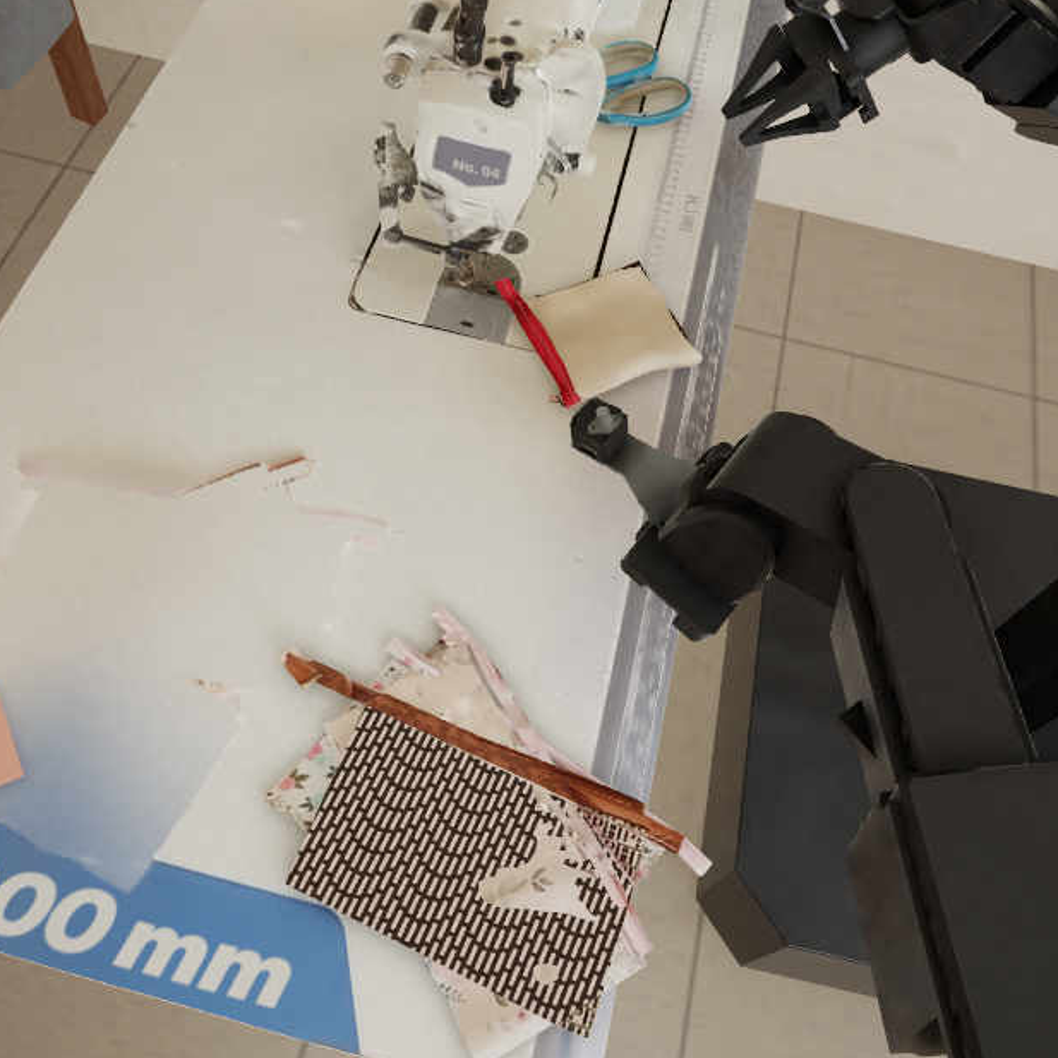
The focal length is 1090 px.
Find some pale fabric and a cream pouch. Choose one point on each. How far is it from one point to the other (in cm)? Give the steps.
Pale fabric: pixel (506, 890), depth ≈ 63.2 cm
Cream pouch: pixel (637, 321), depth ≈ 86.0 cm
Offset across the image ≈ 35.8 cm
Depth offset = 86.0 − 63.2 = 22.8 cm
Total distance = √(offset across the image² + depth offset²) = √(35.8² + 22.8²) = 42.4 cm
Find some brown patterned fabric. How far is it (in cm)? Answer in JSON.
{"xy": [412, 883], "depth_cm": 63.0}
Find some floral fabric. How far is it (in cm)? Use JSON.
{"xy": [314, 772], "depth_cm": 66.3}
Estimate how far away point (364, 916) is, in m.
0.618
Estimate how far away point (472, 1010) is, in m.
0.601
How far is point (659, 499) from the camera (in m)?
0.625
